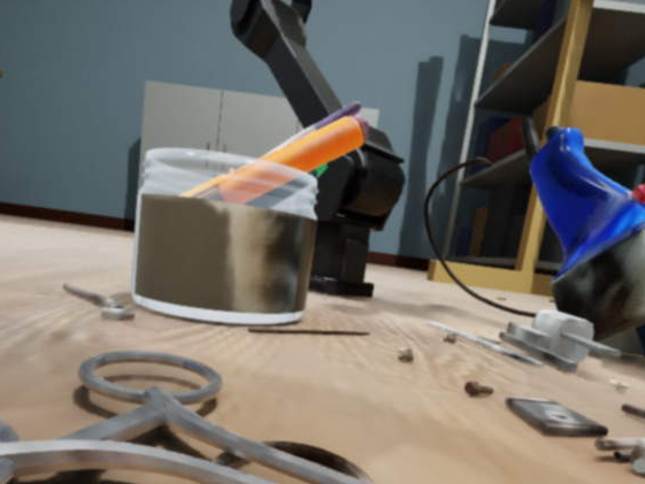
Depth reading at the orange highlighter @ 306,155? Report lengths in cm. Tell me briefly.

22.8 cm, roughly.

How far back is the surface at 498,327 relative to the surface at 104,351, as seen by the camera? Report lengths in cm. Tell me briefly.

Just about 21.9 cm.

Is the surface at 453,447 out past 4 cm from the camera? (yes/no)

yes

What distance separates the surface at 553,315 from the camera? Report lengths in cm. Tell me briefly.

About 24.9 cm.

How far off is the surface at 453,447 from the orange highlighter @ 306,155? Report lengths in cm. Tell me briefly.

About 16.4 cm.

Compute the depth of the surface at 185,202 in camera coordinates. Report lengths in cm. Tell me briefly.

Its depth is about 20.3 cm.

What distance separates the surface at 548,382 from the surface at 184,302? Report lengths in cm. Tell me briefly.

My estimate is 16.7 cm.

